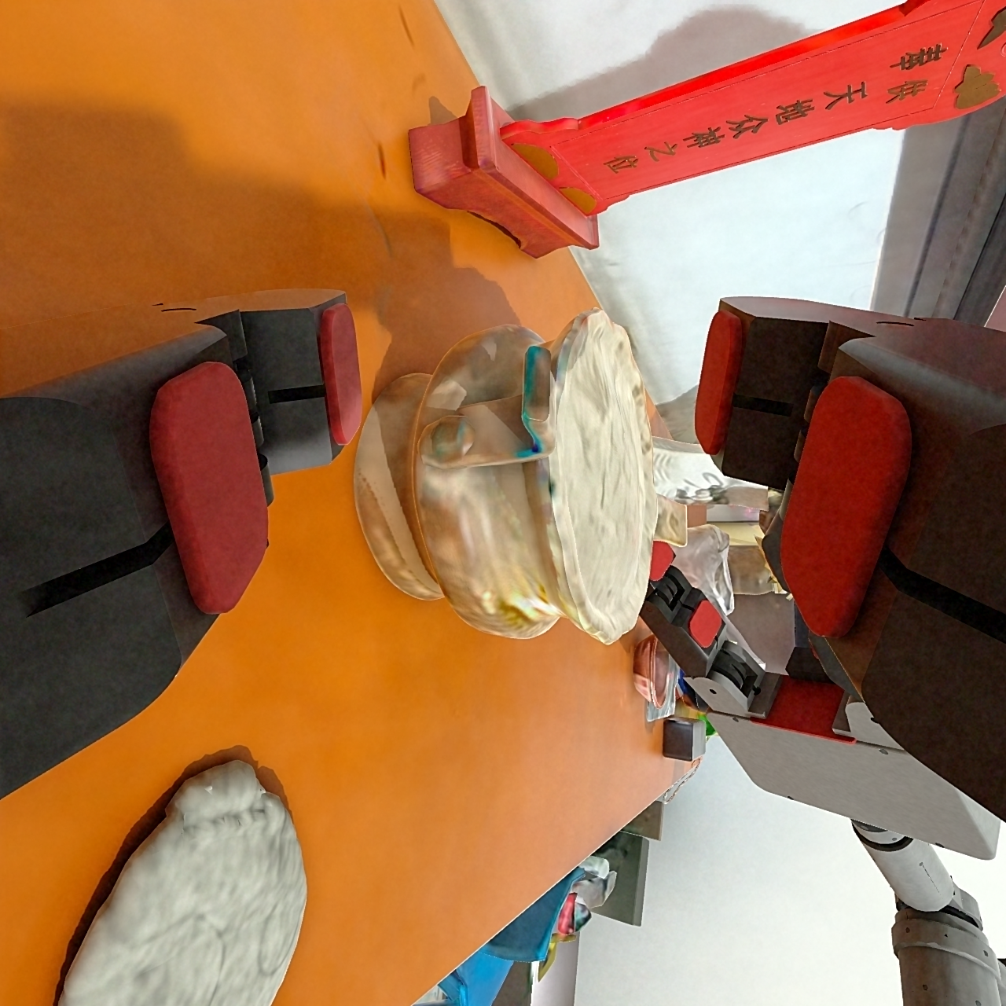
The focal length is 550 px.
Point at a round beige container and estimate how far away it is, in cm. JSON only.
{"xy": [532, 435], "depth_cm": 18.6}
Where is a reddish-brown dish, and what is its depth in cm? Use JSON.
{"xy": [645, 665], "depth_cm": 68.3}
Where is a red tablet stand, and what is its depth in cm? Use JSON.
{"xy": [851, 64], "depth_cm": 26.5}
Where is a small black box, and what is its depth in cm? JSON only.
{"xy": [682, 733], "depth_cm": 82.7}
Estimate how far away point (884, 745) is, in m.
0.368
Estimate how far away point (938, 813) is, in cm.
37.7
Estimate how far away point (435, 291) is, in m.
0.335
